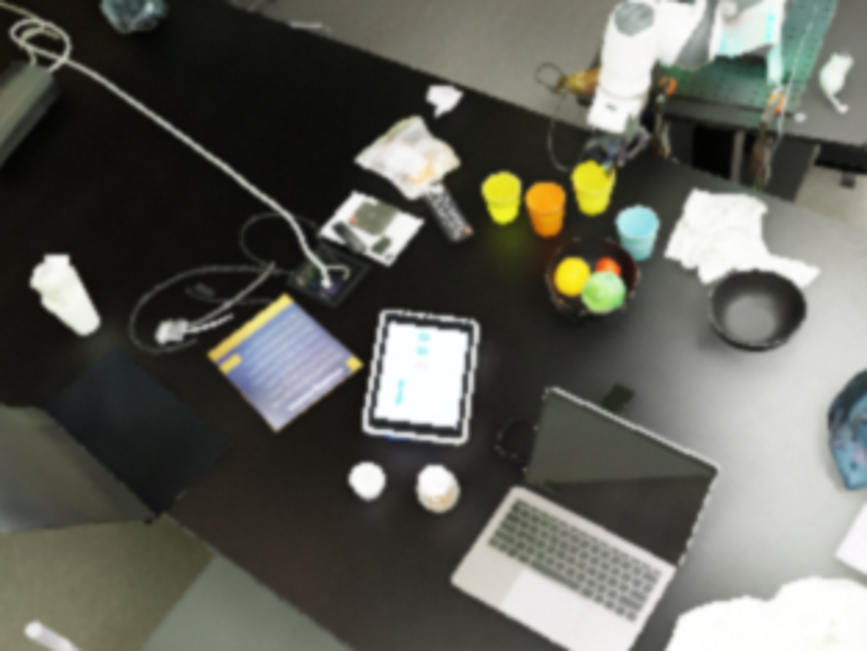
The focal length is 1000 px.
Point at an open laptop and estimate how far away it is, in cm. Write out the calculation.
Pixel: (563, 563)
Endpoints: (536, 631), (638, 426)
Size in pixels = √((638 - 536)² + (631 - 426)²) = 229 px
Physical size ≈ 37.1 cm
Distance from the camera = focal length × physical size / size in pixels = 1000 × 37.1 / 229 = 162.0 cm
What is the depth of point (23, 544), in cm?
274.9
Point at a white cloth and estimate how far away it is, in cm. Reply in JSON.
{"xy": [710, 247], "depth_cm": 193.8}
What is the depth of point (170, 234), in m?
2.264
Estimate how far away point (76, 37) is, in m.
2.738
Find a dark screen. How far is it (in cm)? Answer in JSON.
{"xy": [101, 444], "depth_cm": 197.6}
